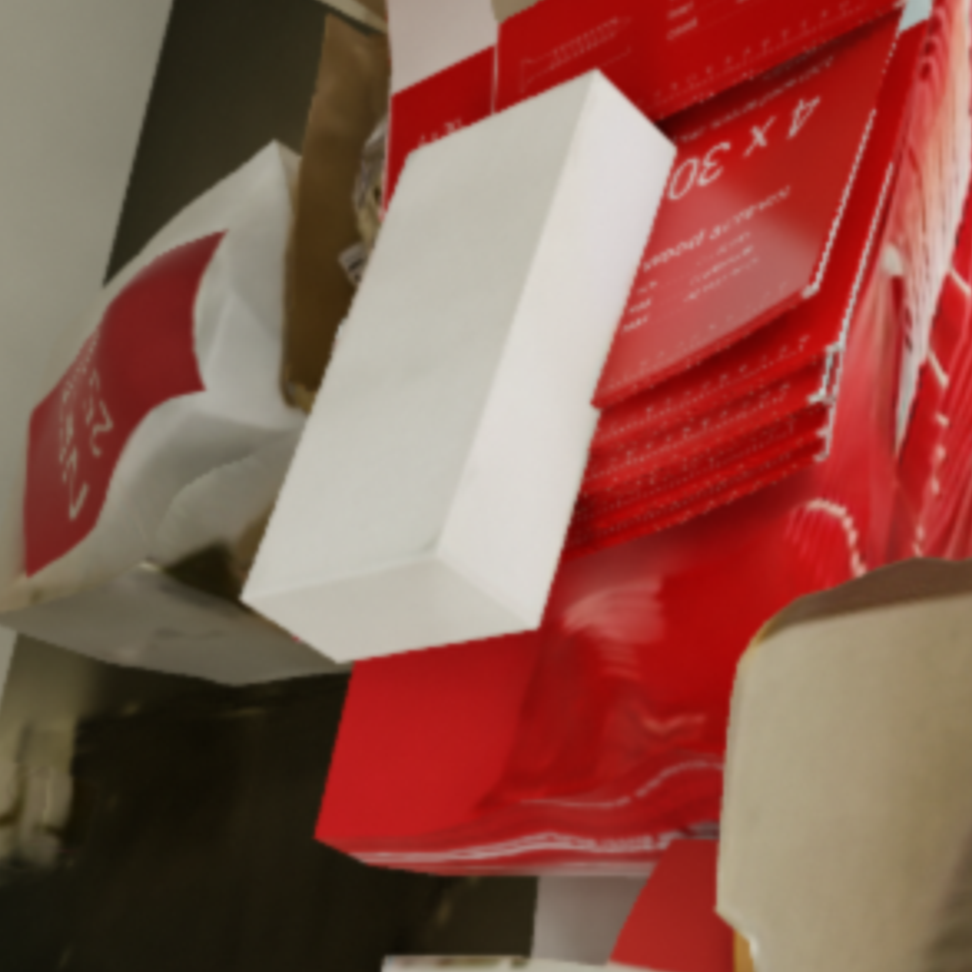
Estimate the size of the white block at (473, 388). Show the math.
Physical span: about 25.9 cm
Opposite edges: (372, 656), (595, 69)
Span in the image = sqrt((595 - 372)^2 + (656 - 69)^2) = 628 px
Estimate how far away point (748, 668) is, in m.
0.561
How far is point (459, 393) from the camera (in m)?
0.716
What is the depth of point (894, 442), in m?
0.681
